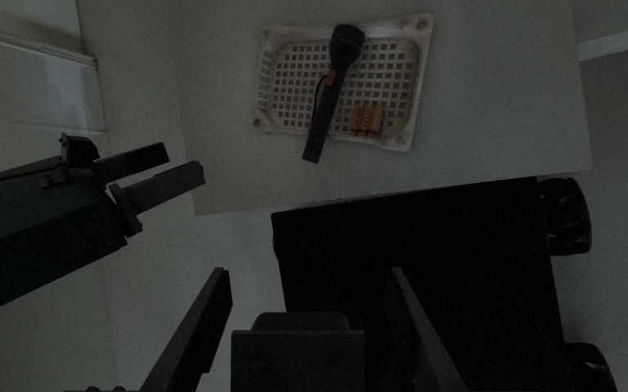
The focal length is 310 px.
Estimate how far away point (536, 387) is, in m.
0.526
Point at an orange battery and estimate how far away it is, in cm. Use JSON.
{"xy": [377, 113], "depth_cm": 45.7}
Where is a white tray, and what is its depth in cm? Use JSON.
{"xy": [413, 31], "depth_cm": 41.1}
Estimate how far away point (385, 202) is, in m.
0.623
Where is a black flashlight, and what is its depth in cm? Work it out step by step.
Location: (343, 41)
Edges: (311, 149), (352, 26)
Size in pixels = √((352 − 311)² + (149 − 26)²) = 130 px
Physical size ≈ 18.2 cm
Depth = focal length × physical size ÷ size in pixels = 310 × 18.2 ÷ 130 = 43.4 cm
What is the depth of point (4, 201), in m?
0.232
